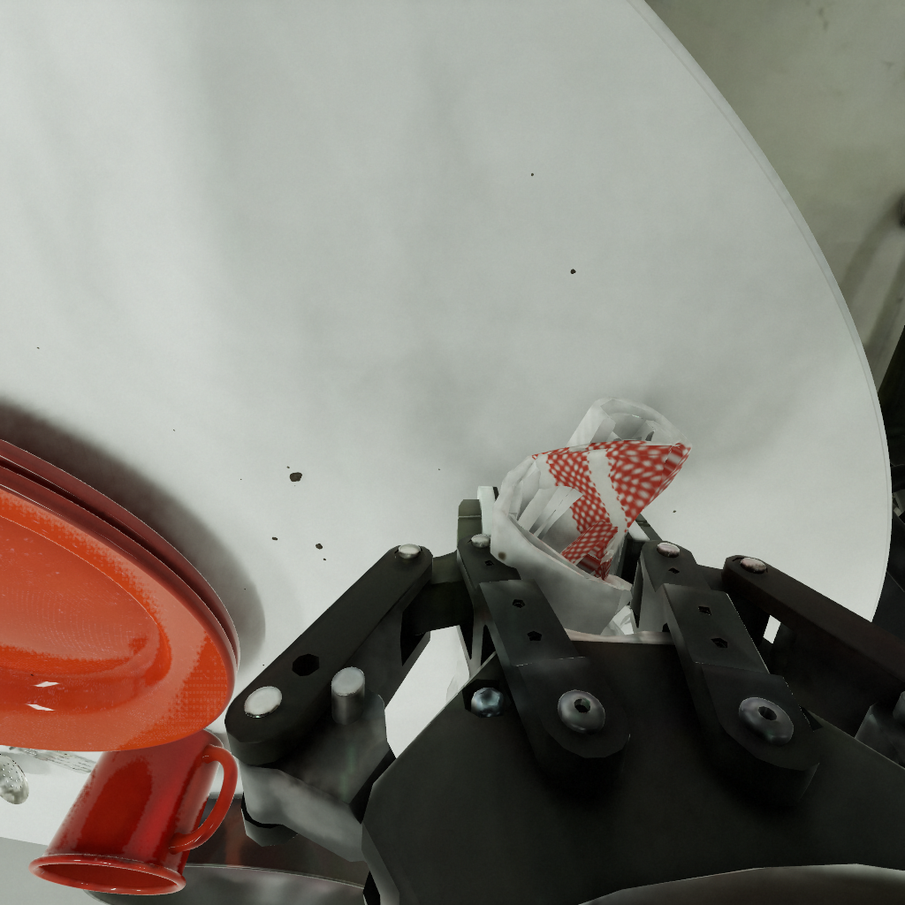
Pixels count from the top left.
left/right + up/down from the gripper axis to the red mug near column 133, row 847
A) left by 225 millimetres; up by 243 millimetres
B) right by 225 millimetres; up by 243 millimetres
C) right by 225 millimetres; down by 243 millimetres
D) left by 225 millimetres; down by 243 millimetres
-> D
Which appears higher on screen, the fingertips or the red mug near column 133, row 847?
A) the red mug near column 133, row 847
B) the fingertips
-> B
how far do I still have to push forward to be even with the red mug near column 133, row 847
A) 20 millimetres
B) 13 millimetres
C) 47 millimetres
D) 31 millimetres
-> D
